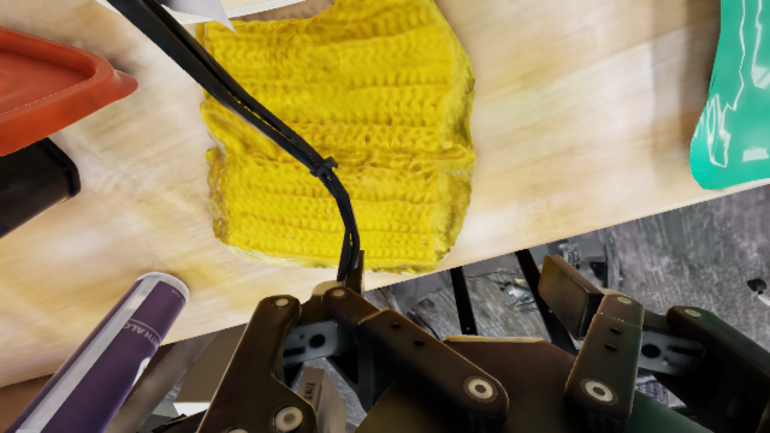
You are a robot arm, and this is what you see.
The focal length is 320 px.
left or right of the jaws: the pump bottle at pixel 122,332
left
What's the spacing between the jaw tips and the surface at 101,288, in millimeters? Number only.
331
The pump bottle at pixel 122,332 — how far ahead of the fingertips along the approach axis, in millimeters? Number only.
40
Tell me the sideways offset of the surface at 452,229 relative to the end effector. (in millimeters) Number only. Positive means right.
17
